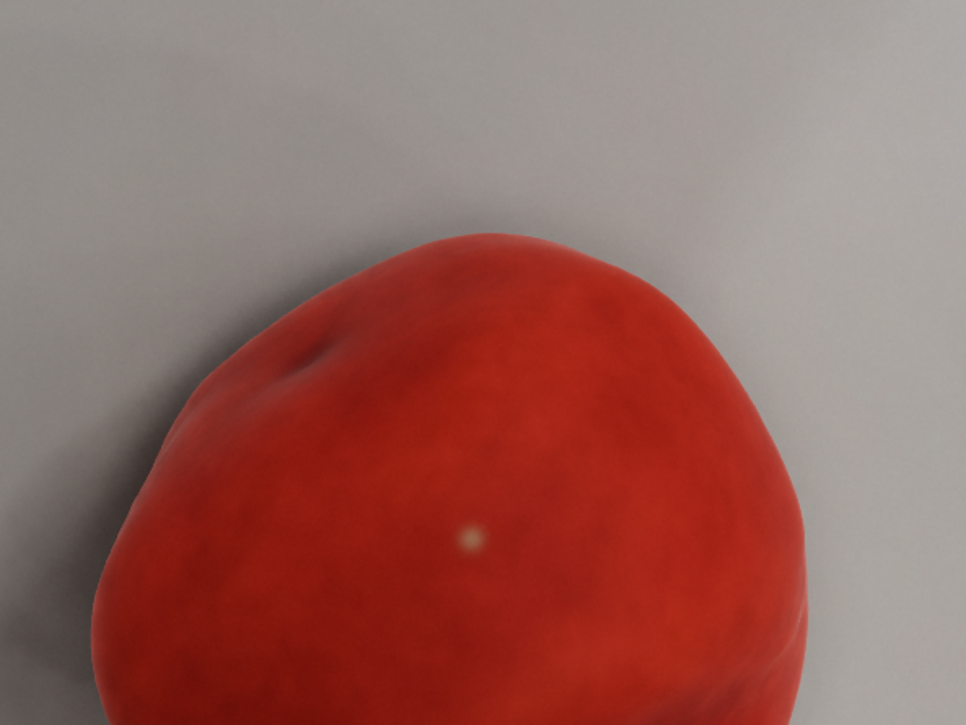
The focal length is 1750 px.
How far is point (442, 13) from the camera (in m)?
0.231
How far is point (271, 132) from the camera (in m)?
0.232
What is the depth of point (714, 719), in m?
0.189
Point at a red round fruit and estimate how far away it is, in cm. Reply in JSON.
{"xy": [316, 611], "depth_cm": 16.7}
